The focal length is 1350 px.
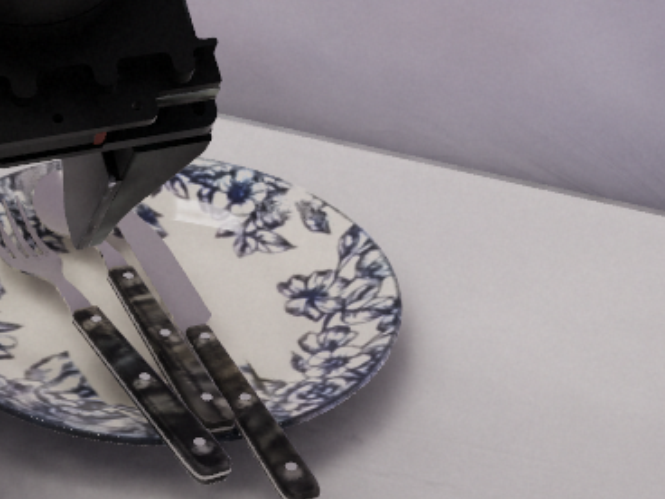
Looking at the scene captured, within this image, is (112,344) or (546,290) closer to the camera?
(112,344)

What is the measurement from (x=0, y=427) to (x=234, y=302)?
0.129m

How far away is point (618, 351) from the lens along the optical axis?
643mm

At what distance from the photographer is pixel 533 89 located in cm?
77.3

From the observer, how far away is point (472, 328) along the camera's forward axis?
0.645m

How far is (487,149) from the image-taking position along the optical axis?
80.0 cm

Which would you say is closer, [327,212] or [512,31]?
[327,212]

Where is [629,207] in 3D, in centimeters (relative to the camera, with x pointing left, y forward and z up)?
(-17.3, 78.7, 2.5)

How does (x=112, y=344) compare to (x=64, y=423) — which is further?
(x=112, y=344)

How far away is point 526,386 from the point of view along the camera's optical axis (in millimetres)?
612

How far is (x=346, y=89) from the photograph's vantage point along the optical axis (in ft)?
2.623

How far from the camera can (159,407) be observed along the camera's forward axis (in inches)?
20.44

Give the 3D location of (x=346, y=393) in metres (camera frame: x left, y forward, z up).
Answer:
(-0.006, 0.553, -0.059)

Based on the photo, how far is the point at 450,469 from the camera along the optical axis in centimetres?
56.0

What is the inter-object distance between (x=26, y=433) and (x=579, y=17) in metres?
0.385

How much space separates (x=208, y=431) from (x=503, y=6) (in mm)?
341

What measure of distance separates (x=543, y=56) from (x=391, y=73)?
0.089 m
